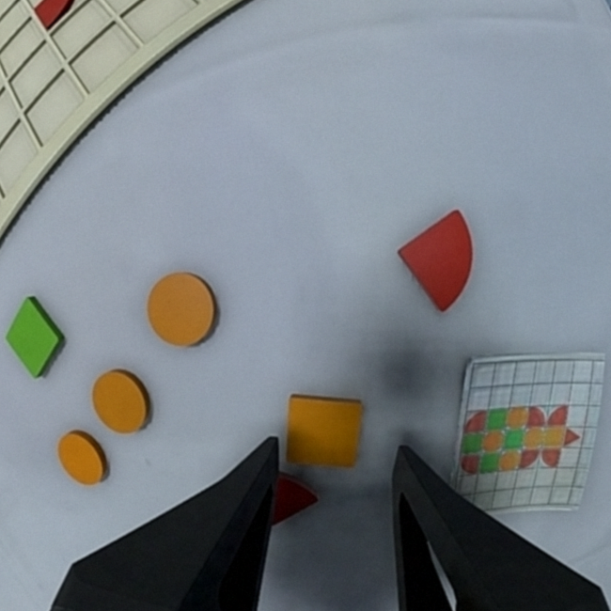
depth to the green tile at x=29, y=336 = 134 millimeters
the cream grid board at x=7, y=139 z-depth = 129 millimeters
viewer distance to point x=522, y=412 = 126 millimeters
